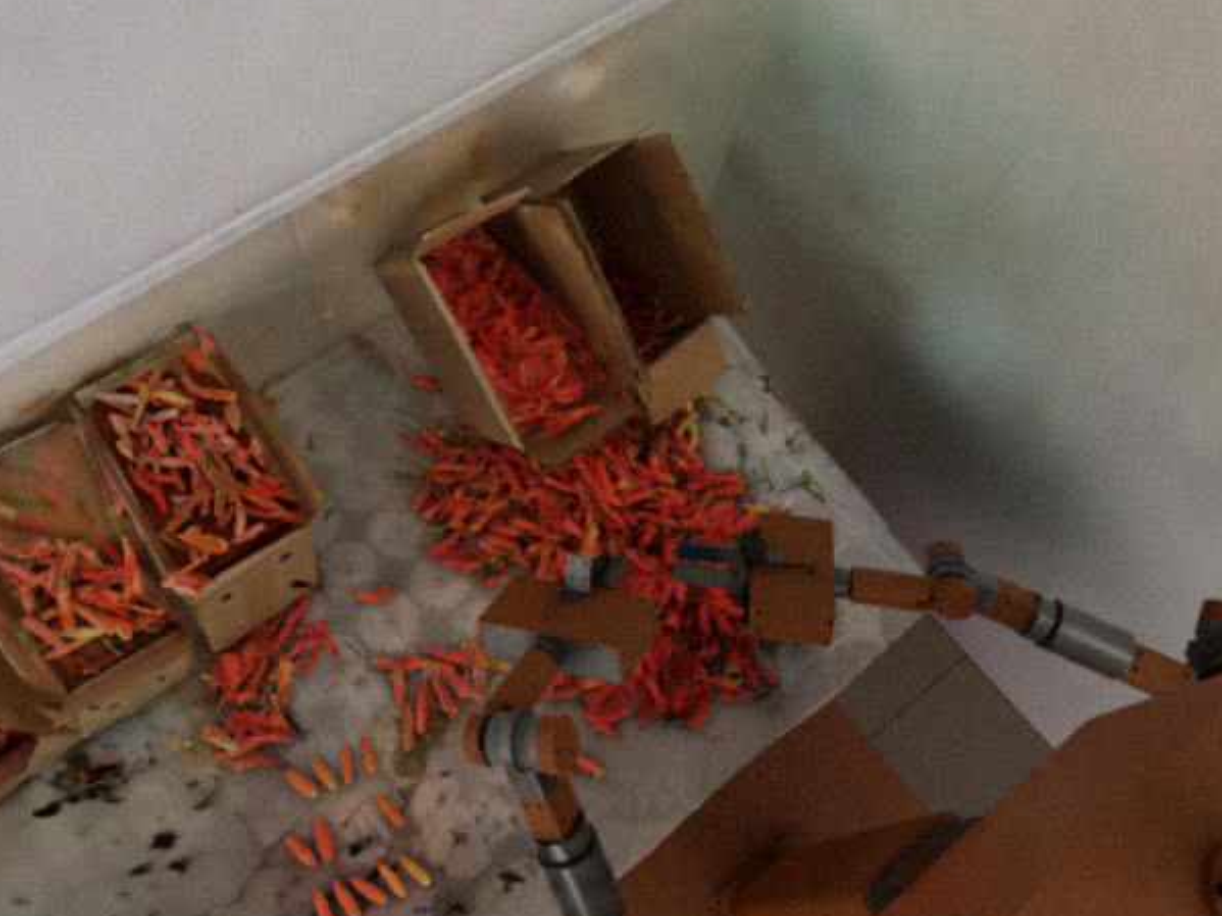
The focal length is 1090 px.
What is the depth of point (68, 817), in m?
1.25
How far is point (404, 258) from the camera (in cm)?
130.3
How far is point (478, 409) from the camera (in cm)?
137.5
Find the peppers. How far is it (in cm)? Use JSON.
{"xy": [205, 521], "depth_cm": 117.0}
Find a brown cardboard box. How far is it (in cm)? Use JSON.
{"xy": [676, 243], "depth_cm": 139.2}
